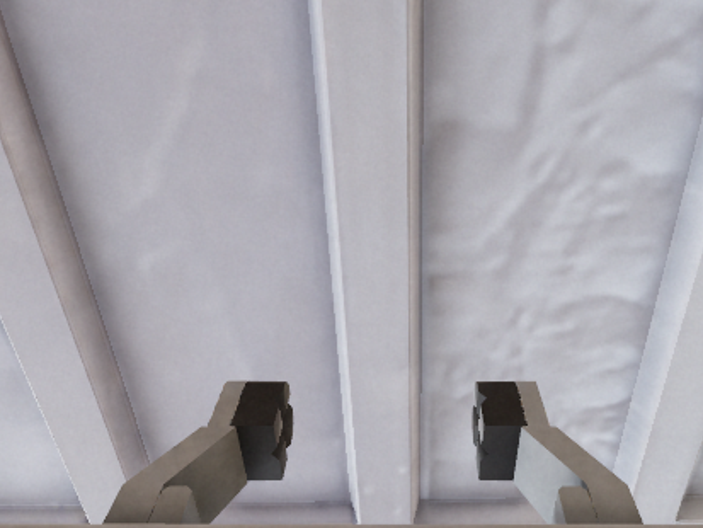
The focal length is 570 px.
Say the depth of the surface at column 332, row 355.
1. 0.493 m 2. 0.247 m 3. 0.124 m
2. 0.247 m
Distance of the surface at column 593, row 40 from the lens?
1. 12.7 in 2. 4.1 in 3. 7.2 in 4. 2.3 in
3. 7.2 in
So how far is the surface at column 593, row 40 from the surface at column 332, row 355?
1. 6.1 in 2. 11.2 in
1. 6.1 in
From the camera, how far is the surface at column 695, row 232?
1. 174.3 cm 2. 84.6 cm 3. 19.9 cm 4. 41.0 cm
3. 19.9 cm
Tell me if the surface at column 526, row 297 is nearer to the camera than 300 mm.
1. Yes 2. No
1. Yes
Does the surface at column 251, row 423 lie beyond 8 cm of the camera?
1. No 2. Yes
2. Yes
